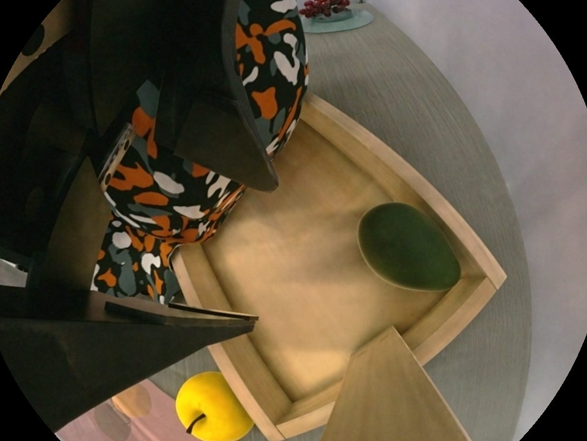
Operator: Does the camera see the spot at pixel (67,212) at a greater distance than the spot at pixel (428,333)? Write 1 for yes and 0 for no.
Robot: 0
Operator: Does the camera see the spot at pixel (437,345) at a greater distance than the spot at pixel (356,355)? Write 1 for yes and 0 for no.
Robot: 0
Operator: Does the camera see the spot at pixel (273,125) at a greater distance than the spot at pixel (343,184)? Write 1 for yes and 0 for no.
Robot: 0
